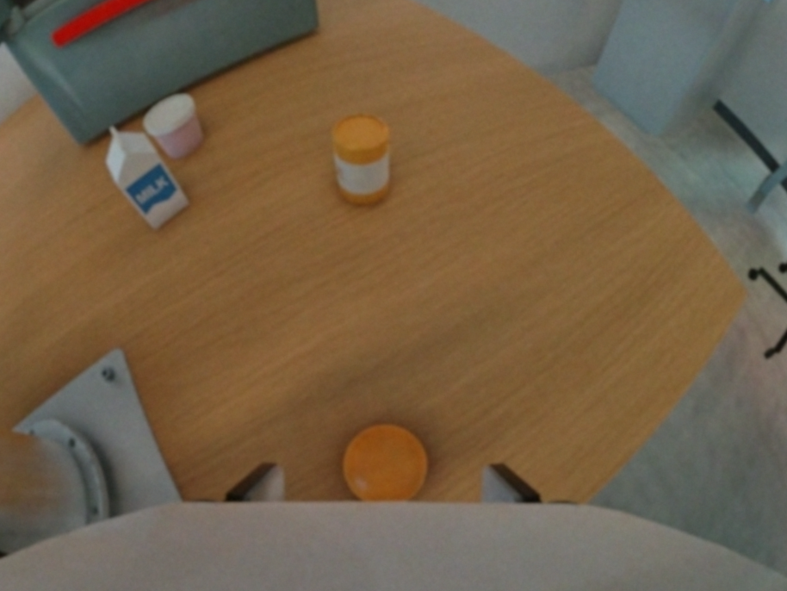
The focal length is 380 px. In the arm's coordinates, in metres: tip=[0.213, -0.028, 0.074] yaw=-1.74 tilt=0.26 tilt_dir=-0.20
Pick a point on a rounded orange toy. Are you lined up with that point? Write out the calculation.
Rounded orange toy: at (390, 472)
Where the gripper would land: (382, 486)
Gap right in the picture ≈ 0.005 m
Gap up in the picture ≈ 0.008 m
Picture right, in the arm's axes = (cos(yaw), sin(yaw)) = (cos(-1.74), sin(-1.74)) = (-0.168, -0.986)
Picture up, in the arm's axes = (-sin(yaw), cos(yaw)) = (0.986, -0.168)
Move = gap right · picture right + gap up · picture up = 0.005 · (-0.168, -0.986) + 0.008 · (0.986, -0.168) = (0.007, -0.006) m
Goal = tip + move = (0.213, -0.028) + (0.007, -0.006) = (0.220, -0.034) m
Distance to move = √(0.007² + (-0.006)²) = 0.009 m
Lined up (within 0.02 m)? 0.009 < 0.02, so yes
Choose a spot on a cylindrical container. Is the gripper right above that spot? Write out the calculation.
Cylindrical container: at (353, 170)
Where the gripper would land: (382, 486)
Gap right in the picture ≈ -0.021 m
Gap up in the picture ≈ 0.218 m
Picture right, in the arm's axes = (cos(yaw), sin(yaw)) = (cos(-1.74), sin(-1.74)) = (-0.168, -0.986)
Picture up, in the arm's axes = (-sin(yaw), cos(yaw)) = (0.986, -0.168)
Move = gap right · picture right + gap up · picture up = -0.021 · (-0.168, -0.986) + 0.218 · (0.986, -0.168) = (0.218, -0.016) m
Goal = tip + move = (0.213, -0.028) + (0.218, -0.016) = (0.431, -0.044) m
Distance to move = √(0.218² + (-0.016)²) = 0.219 m
Lined up (within 0.02 m)? 0.219 ≥ 0.02, so no
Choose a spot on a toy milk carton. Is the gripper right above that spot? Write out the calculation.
Toy milk carton: at (127, 150)
Where the gripper would land: (382, 486)
Gap right in the picture ≈ -0.199 m
Gap up in the picture ≈ 0.225 m
Picture right, in the arm's axes = (cos(yaw), sin(yaw)) = (cos(-1.74), sin(-1.74)) = (-0.168, -0.986)
Picture up, in the arm's axes = (-sin(yaw), cos(yaw)) = (0.986, -0.168)
Move = gap right · picture right + gap up · picture up = -0.199 · (-0.168, -0.986) + 0.225 · (0.986, -0.168) = (0.255, 0.158) m
Goal = tip + move = (0.213, -0.028) + (0.255, 0.158) = (0.468, 0.130) m
Distance to move = √(0.255² + 0.158²) = 0.300 m
Lined up (within 0.02 m)? 0.300 ≥ 0.02, so no
